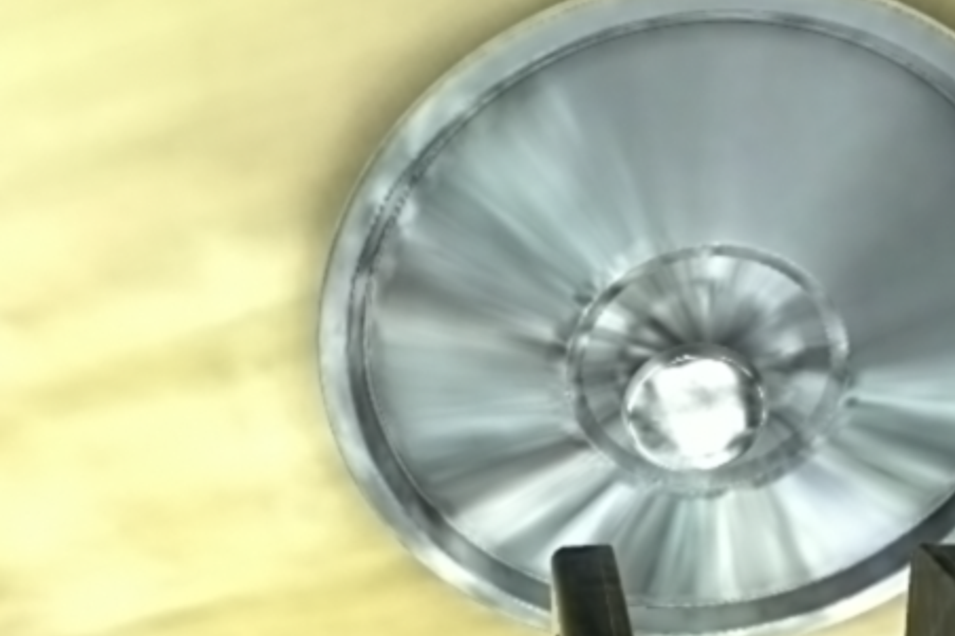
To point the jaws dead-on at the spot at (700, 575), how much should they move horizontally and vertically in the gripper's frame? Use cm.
right: 0.2 / down: 2.2
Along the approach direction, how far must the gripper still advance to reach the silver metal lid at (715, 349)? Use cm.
3.9
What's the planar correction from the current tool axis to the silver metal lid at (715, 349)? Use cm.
left: 0.1 / up: 2.4
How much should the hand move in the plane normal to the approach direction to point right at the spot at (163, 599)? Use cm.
left: 9.3 / down: 3.0
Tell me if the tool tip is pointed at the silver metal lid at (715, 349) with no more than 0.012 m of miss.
No.
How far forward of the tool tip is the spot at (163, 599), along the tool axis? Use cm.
6.9
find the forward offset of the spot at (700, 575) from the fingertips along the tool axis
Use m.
0.061
